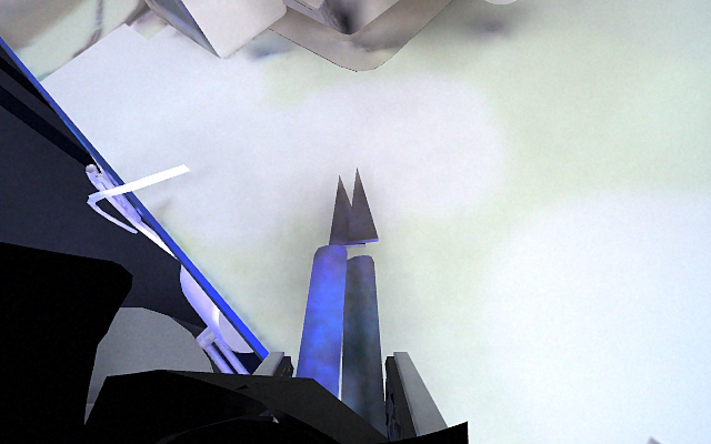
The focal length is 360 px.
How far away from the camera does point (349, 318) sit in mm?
113

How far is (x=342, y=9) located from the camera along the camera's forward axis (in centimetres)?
22.5

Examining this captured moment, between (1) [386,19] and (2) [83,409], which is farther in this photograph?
(1) [386,19]

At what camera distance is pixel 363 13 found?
0.771 feet

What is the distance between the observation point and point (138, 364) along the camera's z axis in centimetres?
67.9

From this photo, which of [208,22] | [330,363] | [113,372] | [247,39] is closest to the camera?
[330,363]

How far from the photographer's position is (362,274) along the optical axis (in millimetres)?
124

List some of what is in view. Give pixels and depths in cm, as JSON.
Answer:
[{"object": "blue thread snips", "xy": [356, 322], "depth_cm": 11.2}]

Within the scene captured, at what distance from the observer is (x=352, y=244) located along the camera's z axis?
138 millimetres

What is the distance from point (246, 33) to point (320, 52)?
58 millimetres

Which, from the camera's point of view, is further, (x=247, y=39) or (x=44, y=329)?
(x=247, y=39)

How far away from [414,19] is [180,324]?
0.68 metres

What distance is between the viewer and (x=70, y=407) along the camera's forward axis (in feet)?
0.04

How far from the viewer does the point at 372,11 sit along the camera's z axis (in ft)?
0.79

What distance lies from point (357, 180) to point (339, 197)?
0.01m

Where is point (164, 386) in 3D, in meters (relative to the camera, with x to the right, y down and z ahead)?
(-0.008, 0.007, 0.015)

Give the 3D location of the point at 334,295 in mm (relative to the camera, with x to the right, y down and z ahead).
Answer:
(-7, 24, 118)
